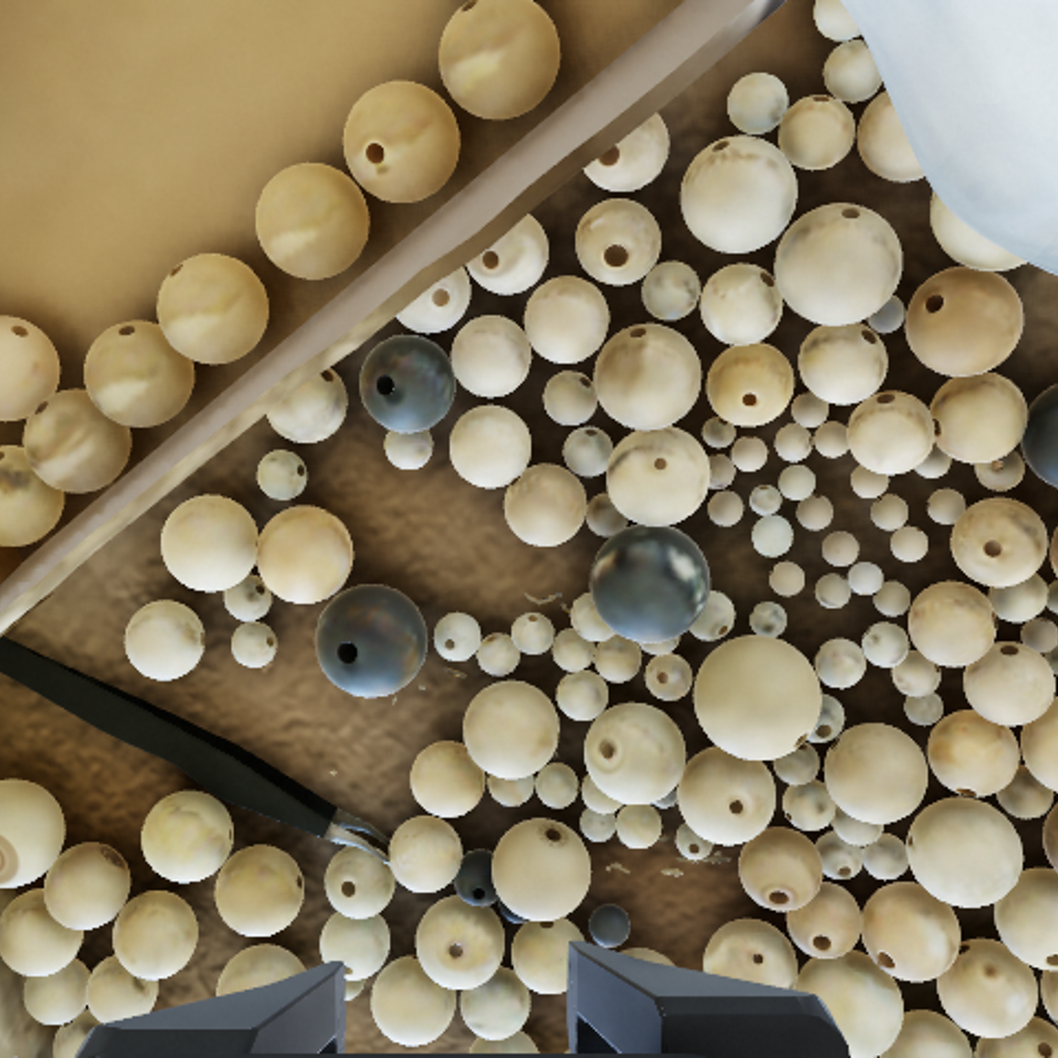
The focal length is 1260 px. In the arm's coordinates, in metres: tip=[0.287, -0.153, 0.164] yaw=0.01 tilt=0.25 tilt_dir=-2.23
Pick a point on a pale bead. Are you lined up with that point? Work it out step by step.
Pale bead: at (741, 710)
Where the gripper would land: (524, 698)
Offset right in the image ~ 0.051 m
Offset up in the image ~ 0.007 m
Image right, in the arm's axes = (cos(yaw), sin(yaw)) = (cos(0.01), sin(0.01)) = (1.000, 0.010)
Image up, in the arm's axes = (-sin(yaw), cos(yaw)) = (-0.010, 1.000)
Move = offset right * image right + offset up * image up = 0.051 * (1.000, 0.010) + 0.007 * (-0.010, 1.000) = (0.051, 0.008) m
Target = tip + move = (0.287, -0.153) + (0.051, 0.008) = (0.338, -0.145) m
Length of the move = sqrt(0.051**2 + 0.008**2) = 0.052 m
Lined up (within 0.02 m)? 0.052 >= 0.02, so no
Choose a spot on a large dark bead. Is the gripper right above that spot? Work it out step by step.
Large dark bead: at (369, 644)
Where the gripper would land: (524, 698)
Offset right in the image ~ -0.036 m
Offset up in the image ~ 0.017 m
Image right, in the arm's axes = (cos(yaw), sin(yaw)) = (cos(0.01), sin(0.01)) = (1.000, 0.010)
Image up, in the arm's axes = (-sin(yaw), cos(yaw)) = (-0.010, 1.000)
Move = offset right * image right + offset up * image up = -0.036 * (1.000, 0.010) + 0.017 * (-0.010, 1.000) = (-0.036, 0.017) m
Target = tip + move = (0.287, -0.153) + (-0.036, 0.017) = (0.251, -0.136) m
Length of the move = sqrt((-0.036)**2 + 0.017**2) = 0.040 m
Lined up (within 0.02 m)? 0.040 >= 0.02, so no
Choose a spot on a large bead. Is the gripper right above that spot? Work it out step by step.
Large bead: at (406, 992)
Where the gripper would land: (524, 698)
Offset right in the image ~ -0.030 m
Offset up in the image ~ -0.089 m
Image right, in the arm's axes = (cos(yaw), sin(yaw)) = (cos(0.01), sin(0.01)) = (1.000, 0.010)
Image up, in the arm's axes = (-sin(yaw), cos(yaw)) = (-0.010, 1.000)
Move = offset right * image right + offset up * image up = -0.030 * (1.000, 0.010) + (-0.089) * (-0.010, 1.000) = (-0.029, -0.089) m
Target = tip + move = (0.287, -0.153) + (-0.029, -0.089) = (0.258, -0.242) m
Length of the move = sqrt((-0.029)**2 + (-0.089)**2) = 0.094 m
Lined up (within 0.02 m)? 0.094 >= 0.02, so no
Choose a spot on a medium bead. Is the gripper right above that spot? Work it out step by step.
Medium bead: at (981, 424)
Where the gripper would land: (524, 698)
Offset right in the image ~ 0.098 m
Offset up in the image ~ 0.075 m
Image right, in the arm's axes = (cos(yaw), sin(yaw)) = (cos(0.01), sin(0.01)) = (1.000, 0.010)
Image up, in the arm's axes = (-sin(yaw), cos(yaw)) = (-0.010, 1.000)
Move = offset right * image right + offset up * image up = 0.098 * (1.000, 0.010) + 0.075 * (-0.010, 1.000) = (0.097, 0.076) m
Target = tip + move = (0.287, -0.153) + (0.097, 0.076) = (0.384, -0.077) m
Length of the move = sqrt(0.097**2 + 0.076**2) = 0.123 m
Lined up (within 0.02 m)? 0.123 >= 0.02, so no
